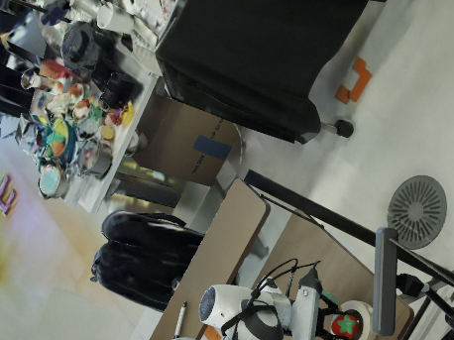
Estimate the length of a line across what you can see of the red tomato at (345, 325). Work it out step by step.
Actual size: about 5.2 cm
Edges: (333, 322), (357, 329)
Apparent size = sqrt((357 - 333)^2 + (329 - 322)^2) = 25 px
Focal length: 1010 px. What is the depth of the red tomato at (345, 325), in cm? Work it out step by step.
Depth = focal length * actual size / apparent size = 1010 * 5.2 / 25 = 210.1 cm
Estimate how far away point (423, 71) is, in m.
3.175
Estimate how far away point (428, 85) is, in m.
3.147
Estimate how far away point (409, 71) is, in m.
3.217
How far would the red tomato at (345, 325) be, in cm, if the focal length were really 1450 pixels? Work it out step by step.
Depth = focal length * actual size / apparent size = 1450 * 5.2 / 25 = 301.6 cm
